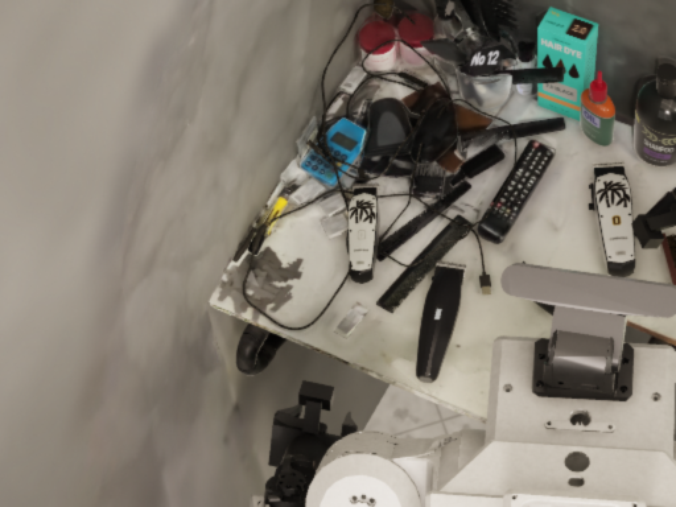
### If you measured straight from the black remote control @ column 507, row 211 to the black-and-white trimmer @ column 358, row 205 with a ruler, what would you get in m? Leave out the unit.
0.2

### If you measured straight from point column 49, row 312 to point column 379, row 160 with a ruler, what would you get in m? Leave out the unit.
0.7

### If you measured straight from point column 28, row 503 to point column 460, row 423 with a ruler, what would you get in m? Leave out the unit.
1.4

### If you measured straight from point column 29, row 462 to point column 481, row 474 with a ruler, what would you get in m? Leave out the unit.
0.8

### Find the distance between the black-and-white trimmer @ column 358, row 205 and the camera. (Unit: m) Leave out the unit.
2.9

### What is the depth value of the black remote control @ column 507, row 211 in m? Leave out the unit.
2.9

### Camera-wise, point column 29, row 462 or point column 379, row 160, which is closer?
point column 29, row 462

